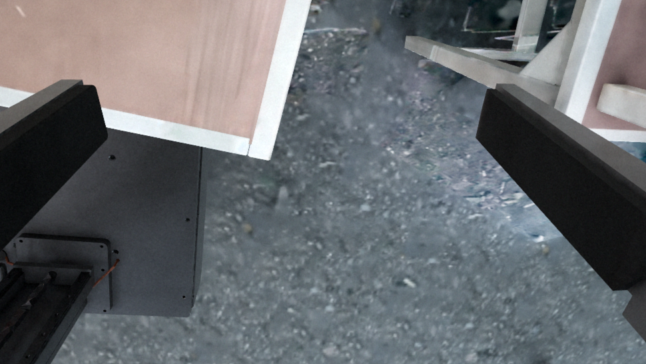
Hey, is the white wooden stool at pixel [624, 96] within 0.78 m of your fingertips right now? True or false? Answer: true
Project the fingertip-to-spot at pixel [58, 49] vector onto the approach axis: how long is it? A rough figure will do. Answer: ~0.28 m
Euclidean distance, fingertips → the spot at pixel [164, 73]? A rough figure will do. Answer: ~0.32 m
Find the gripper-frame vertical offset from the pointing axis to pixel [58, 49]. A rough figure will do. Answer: down: 0.05 m
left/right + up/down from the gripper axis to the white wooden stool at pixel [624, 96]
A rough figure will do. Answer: right: 0.32 m / down: 0.11 m
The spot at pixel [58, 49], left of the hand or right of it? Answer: left
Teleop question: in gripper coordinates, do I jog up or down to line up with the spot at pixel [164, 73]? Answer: down
